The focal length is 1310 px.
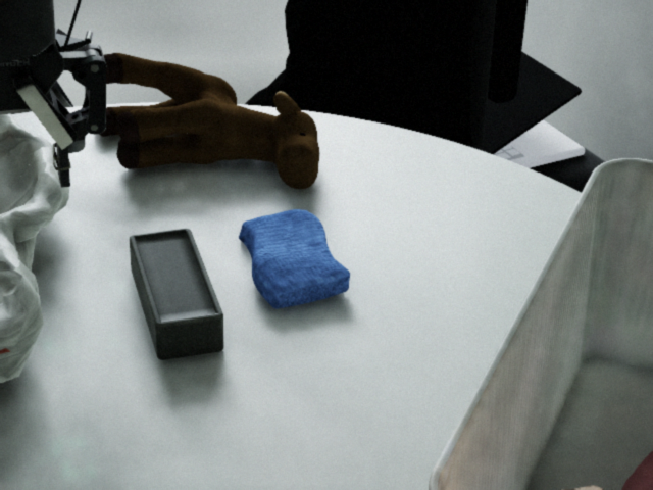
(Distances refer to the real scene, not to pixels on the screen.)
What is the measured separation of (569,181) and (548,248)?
0.76m

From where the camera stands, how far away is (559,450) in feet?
2.80

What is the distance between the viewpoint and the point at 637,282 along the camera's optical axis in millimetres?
902

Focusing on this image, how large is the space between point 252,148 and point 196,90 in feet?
0.28

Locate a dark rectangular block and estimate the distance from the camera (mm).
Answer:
(182,293), 950 mm

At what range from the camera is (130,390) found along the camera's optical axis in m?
0.90

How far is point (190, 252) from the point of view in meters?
1.00

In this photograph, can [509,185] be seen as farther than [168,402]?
Yes

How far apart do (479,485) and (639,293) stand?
10.87 inches

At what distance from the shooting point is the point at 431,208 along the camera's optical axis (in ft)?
3.69

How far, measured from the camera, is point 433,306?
3.271 ft

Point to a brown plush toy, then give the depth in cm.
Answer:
[232,131], 115.5 cm

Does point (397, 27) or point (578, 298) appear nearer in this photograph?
point (578, 298)

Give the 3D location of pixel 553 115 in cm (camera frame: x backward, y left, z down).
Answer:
(-232.5, -40.1, -22.8)

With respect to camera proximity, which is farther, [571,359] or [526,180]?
[526,180]

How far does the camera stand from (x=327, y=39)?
5.630 ft

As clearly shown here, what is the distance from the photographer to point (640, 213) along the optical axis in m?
0.88

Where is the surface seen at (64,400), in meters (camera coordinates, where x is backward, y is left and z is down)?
(-0.890, 0.177, 0.105)

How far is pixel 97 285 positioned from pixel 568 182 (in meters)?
0.95
